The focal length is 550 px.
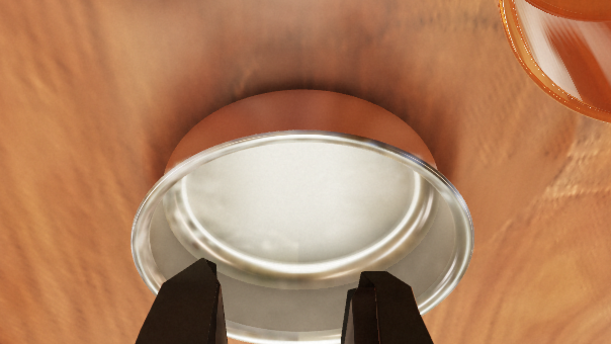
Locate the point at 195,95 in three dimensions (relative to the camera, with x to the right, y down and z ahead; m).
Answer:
(-0.031, -0.022, 0.156)

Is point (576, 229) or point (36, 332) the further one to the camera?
point (36, 332)

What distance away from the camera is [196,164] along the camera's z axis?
0.443ft

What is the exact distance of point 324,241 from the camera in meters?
0.200

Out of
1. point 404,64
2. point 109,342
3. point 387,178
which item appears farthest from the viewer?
point 109,342

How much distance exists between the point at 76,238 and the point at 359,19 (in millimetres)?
129

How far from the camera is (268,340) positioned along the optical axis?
19.4 cm

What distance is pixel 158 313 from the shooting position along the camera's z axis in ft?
0.290

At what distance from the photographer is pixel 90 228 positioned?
194mm

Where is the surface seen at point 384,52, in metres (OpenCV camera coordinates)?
(0.021, -0.032, 0.147)

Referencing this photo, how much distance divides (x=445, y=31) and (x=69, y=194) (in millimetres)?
129

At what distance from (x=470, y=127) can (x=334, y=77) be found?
4.5 centimetres

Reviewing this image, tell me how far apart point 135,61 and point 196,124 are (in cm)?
2.4

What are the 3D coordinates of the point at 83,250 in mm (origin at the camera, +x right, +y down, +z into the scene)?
(-83, 29, 203)

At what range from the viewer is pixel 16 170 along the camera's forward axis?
0.571ft

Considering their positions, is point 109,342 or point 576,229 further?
point 109,342

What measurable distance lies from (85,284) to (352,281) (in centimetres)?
10.6

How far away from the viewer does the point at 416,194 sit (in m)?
0.184

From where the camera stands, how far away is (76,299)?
8.87 inches

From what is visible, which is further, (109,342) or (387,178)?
(109,342)

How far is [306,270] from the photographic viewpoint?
8.28 inches

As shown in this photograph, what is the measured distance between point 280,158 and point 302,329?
6.6 centimetres

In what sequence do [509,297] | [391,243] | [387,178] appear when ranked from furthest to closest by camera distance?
[509,297], [391,243], [387,178]
